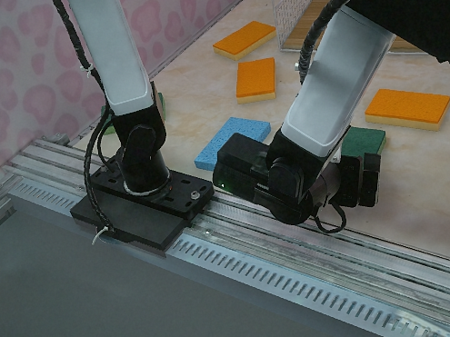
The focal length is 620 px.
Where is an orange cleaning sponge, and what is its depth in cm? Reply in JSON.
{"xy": [234, 50], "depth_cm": 119.3}
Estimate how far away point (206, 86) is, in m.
1.151
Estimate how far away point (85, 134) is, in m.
1.139
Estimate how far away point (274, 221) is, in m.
0.855
